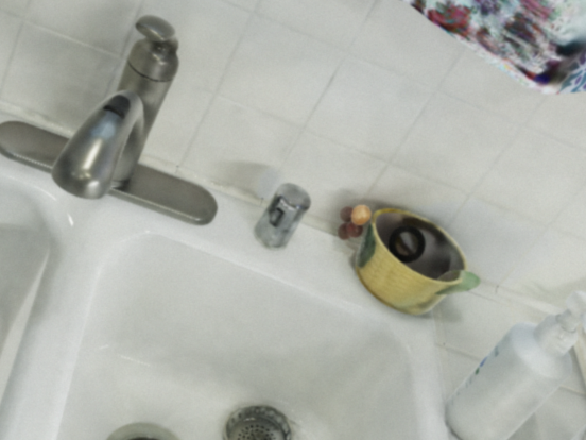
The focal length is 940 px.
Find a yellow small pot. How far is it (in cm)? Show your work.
Pixel: (409, 284)
Edge pixels: (369, 223), (443, 297)
Apparent size = √((443 − 369)² + (297 − 223)²) = 105 px
Real size ≈ 11.9 cm
Distance from the camera = focal length × real size ÷ apparent size = 940 × 11.9 ÷ 105 = 106.5 cm
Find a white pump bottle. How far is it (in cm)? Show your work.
Pixel: (479, 420)
Edge pixels: (498, 341), (551, 393)
Apparent size = √((551 − 498)² + (393 − 341)²) = 74 px
Real size ≈ 7.0 cm
Distance from the camera = focal length × real size ÷ apparent size = 940 × 7.0 ÷ 74 = 88.9 cm
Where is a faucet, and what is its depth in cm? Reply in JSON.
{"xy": [123, 122], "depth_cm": 80.5}
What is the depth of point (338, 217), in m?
1.16
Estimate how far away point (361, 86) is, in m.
1.05
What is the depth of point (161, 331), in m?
1.13
